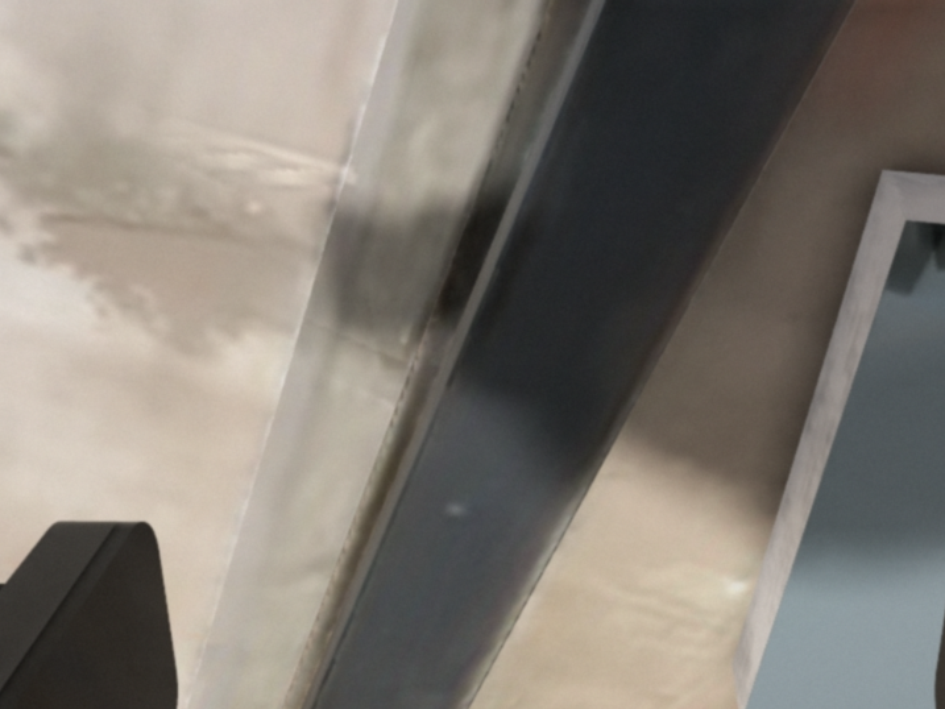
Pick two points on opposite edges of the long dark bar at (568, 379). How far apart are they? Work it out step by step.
True span ≈ 3.8 cm
Edge pixels: (460, 320), (630, 413)
Span in the image = √((630 - 460)² + (413 - 320)²) = 194 px
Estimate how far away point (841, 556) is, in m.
0.257
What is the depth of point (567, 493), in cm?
22.7
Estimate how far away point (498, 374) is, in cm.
21.1
